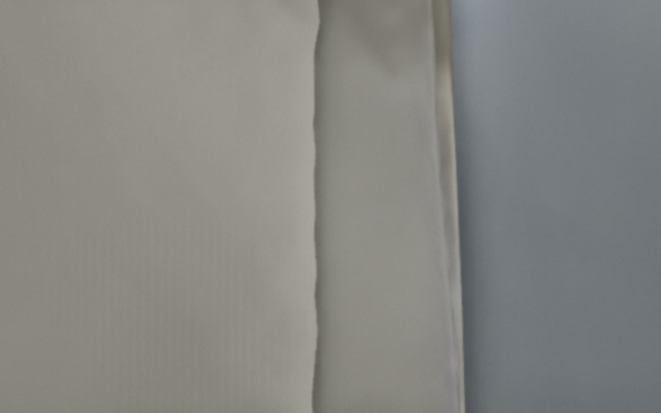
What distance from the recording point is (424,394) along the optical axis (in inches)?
4.68

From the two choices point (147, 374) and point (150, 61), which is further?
point (150, 61)

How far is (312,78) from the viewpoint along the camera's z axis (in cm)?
14.0

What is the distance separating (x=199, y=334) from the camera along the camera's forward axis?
0.117m

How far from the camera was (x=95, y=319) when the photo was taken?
0.117 metres

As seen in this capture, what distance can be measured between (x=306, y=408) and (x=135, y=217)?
65 millimetres

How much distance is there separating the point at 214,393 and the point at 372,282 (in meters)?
0.048

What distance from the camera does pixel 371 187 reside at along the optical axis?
0.134m

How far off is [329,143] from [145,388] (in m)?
0.079

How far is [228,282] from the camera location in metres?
0.121

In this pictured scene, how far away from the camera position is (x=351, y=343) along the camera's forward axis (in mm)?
122

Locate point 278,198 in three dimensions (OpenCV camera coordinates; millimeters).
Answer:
(-14, -2, 128)

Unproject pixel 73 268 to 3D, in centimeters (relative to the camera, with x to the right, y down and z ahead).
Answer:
(-6.5, 1.6, 12.1)

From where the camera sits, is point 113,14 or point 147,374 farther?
point 113,14

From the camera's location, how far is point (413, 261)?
12.8 centimetres

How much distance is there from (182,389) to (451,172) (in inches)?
3.83

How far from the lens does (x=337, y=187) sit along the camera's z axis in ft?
0.439

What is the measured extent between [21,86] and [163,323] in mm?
81

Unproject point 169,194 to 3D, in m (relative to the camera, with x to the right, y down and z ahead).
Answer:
(-0.043, -0.003, 0.127)

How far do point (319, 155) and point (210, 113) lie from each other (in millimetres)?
33
